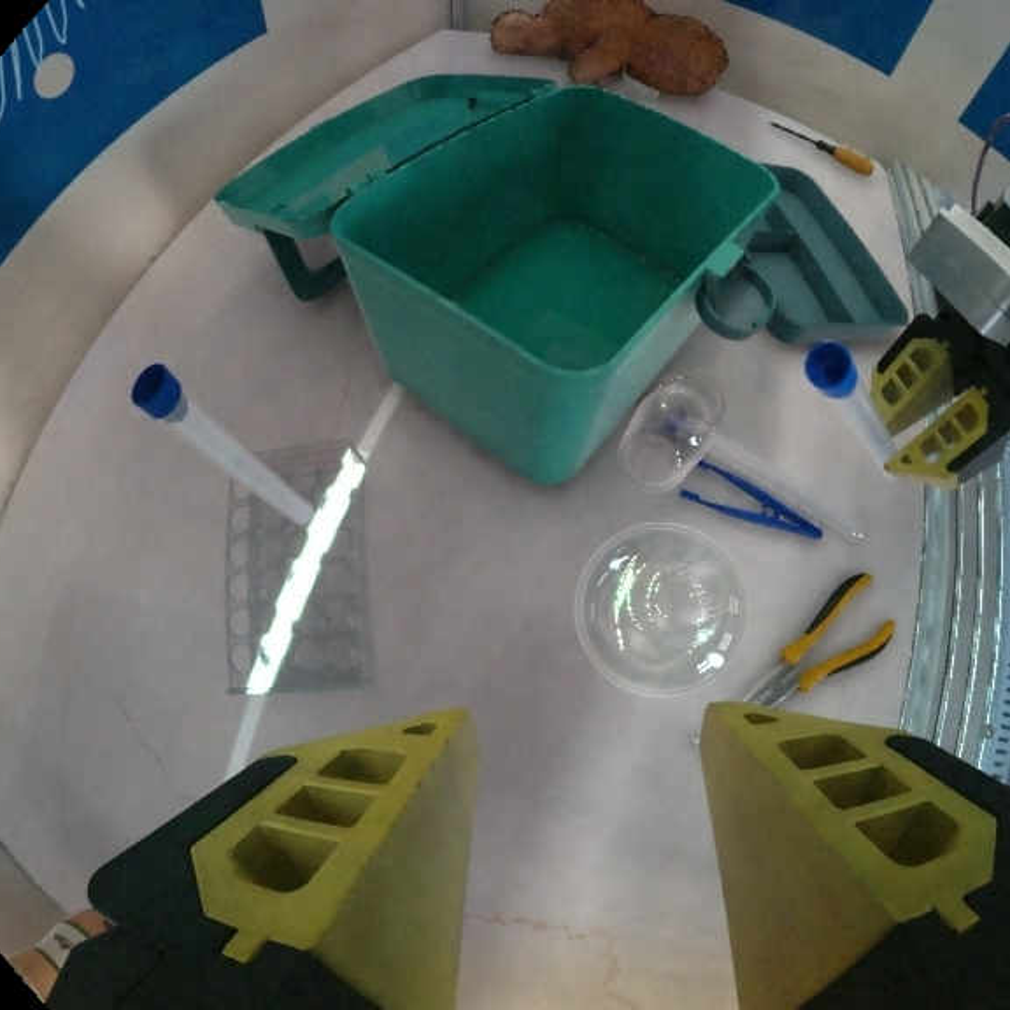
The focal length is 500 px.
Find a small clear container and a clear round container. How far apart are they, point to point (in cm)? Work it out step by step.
Small clear container: at (672, 437), depth ≈ 24.2 cm
Clear round container: at (633, 604), depth ≈ 22.3 cm
Offset across the image ≈ 8.1 cm
Depth offset = 24.2 − 22.3 = 1.9 cm
Distance = √(offset across the image² + depth offset²) = √(8.1² + 1.9²) = 8.3 cm
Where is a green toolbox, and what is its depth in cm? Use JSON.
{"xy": [574, 307], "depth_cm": 33.4}
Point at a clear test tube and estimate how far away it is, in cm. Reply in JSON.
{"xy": [849, 409], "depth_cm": 14.7}
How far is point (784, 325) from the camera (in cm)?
33.4
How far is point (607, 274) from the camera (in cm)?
34.9
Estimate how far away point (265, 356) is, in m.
0.295
